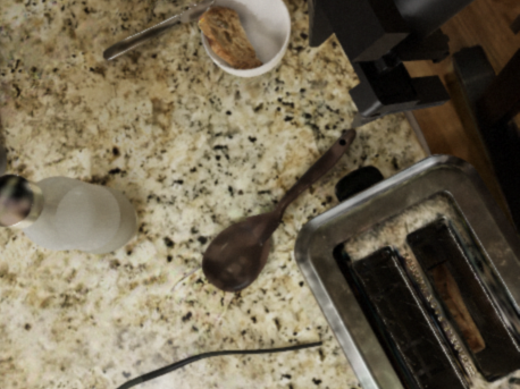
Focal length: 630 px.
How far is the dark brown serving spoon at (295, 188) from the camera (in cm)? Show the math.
True size ~ 25.0 cm
Edges: (212, 284), (348, 129)
Size in pixels = sqrt((348 - 212)**2 + (284 - 129)**2) = 206 px
Distance from the camera = focal length * true size / size in pixels = 630 * 25.0 / 206 = 76.5 cm
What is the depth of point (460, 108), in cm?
164.6
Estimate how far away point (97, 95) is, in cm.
82.6
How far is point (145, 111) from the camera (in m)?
0.814
